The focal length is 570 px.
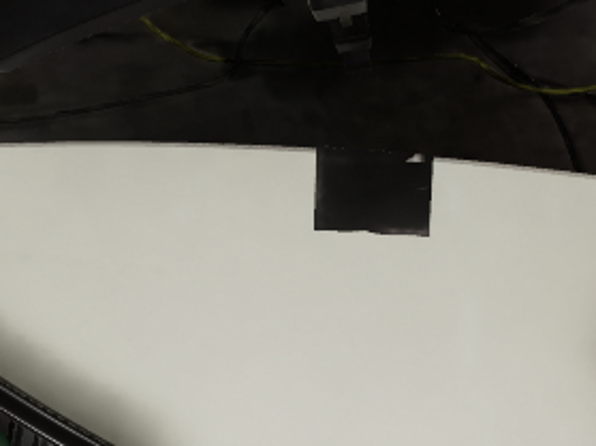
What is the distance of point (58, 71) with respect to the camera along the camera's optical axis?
106.3cm

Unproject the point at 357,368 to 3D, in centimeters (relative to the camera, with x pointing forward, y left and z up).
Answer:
(25.3, -2.6, -6.6)

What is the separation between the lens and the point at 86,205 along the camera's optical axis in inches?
10.35

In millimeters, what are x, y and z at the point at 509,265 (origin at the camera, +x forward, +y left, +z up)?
(237, -92, -18)

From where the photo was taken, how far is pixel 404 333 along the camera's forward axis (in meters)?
0.25

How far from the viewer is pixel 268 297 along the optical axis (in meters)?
0.26

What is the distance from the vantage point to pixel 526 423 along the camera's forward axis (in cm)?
24.5

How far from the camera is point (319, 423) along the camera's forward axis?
0.852ft

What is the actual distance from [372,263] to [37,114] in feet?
3.41

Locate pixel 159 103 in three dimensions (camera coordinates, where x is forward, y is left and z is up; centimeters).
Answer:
(104.0, 26.3, 22.3)

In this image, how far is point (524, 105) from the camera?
37.03 inches

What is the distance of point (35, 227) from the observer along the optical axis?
0.27 m

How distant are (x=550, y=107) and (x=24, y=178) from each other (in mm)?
891

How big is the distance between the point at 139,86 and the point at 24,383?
2.771 ft

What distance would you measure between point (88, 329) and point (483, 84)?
33.53 inches

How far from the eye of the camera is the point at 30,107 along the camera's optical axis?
1082 mm
